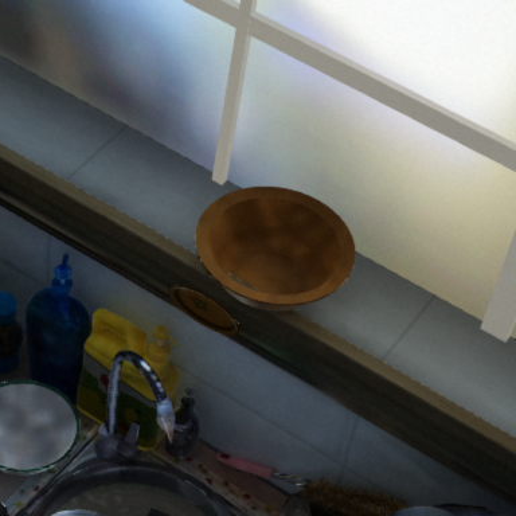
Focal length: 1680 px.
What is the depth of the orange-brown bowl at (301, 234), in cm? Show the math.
Actual size: about 24.2 cm
Opposite edges: (196, 248), (354, 248)
Apparent size = 354 - 196 = 158 px
Distance = focal length * actual size / apparent size = 1680 * 24.2 / 158 = 257.3 cm
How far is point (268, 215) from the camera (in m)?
2.623
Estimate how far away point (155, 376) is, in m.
2.558
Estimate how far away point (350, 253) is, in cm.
254.1
